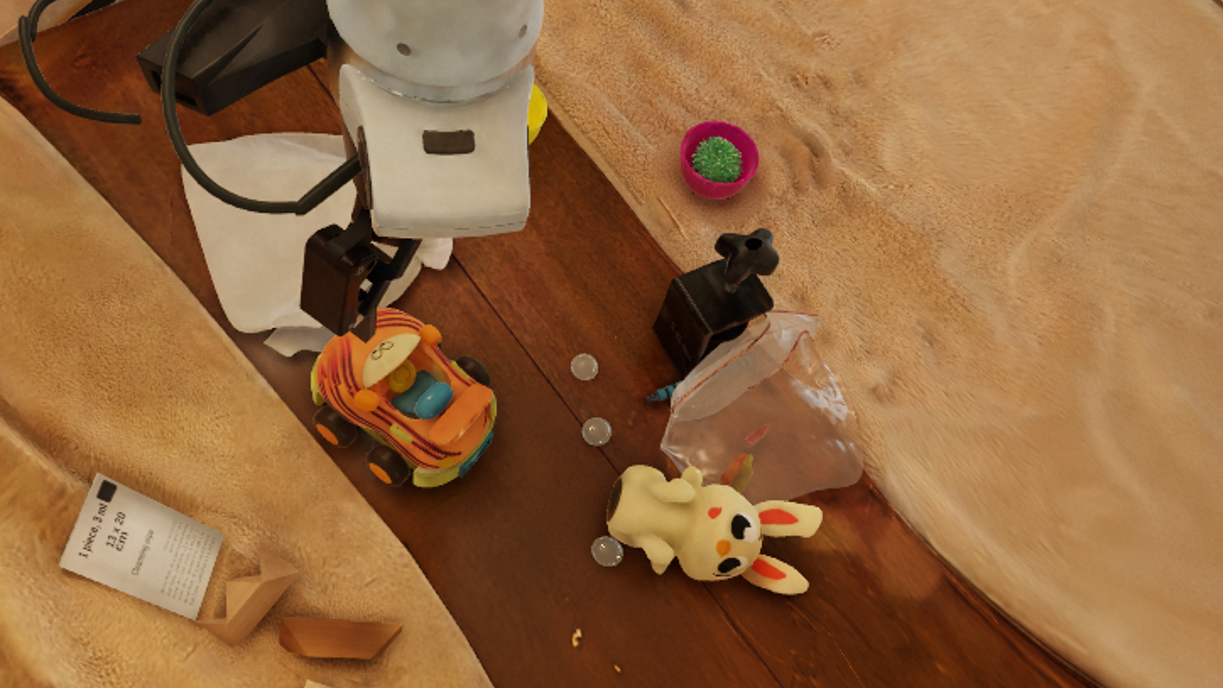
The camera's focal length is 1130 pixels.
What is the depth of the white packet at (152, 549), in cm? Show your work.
Physical size ~ 8.3 cm
Edges: (78, 519), (210, 572)
Size in pixels = sqrt((210 - 78)**2 + (572 - 519)**2) = 142 px
Distance = focal length * physical size / size in pixels = 1130 * 8.3 / 142 = 66.0 cm
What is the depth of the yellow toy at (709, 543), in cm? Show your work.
Physical size ~ 6.0 cm
Edges: (704, 579), (719, 485)
Size in pixels = sqrt((719 - 704)**2 + (579 - 485)**2) = 95 px
Distance = focal length * physical size / size in pixels = 1130 * 6.0 / 95 = 71.4 cm
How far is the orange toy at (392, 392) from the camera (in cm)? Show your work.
Physical size ~ 11.9 cm
Edges: (328, 343), (478, 458)
Size in pixels = sqrt((478 - 328)**2 + (458 - 343)**2) = 189 px
Distance = focal length * physical size / size in pixels = 1130 * 11.9 / 189 = 71.1 cm
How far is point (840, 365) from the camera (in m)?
0.816
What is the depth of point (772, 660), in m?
0.719
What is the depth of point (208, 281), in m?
0.776
